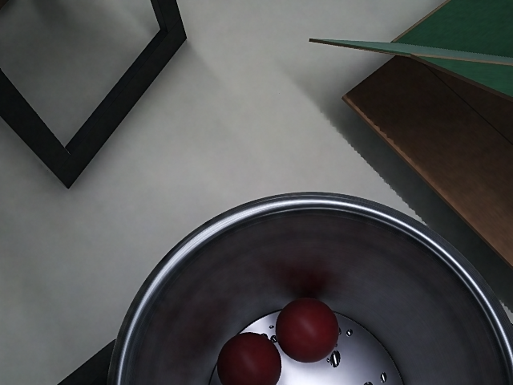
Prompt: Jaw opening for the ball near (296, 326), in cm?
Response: 1.7

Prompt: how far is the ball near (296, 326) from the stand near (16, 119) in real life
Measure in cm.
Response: 13.1

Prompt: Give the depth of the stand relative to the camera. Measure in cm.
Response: 20.9

